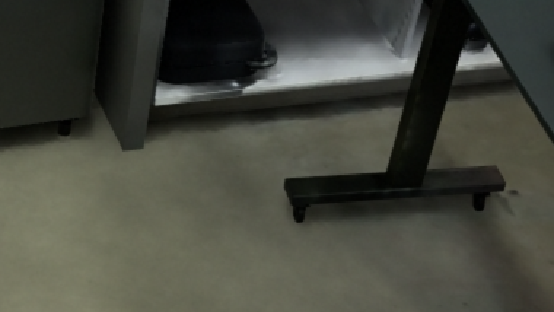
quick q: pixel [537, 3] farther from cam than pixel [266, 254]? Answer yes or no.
no
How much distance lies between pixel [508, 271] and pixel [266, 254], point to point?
0.57 meters
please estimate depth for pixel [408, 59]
4.03 meters
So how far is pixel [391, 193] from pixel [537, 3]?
1.08 meters
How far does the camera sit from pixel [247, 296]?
3.43 meters
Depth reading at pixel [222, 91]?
3.79 meters
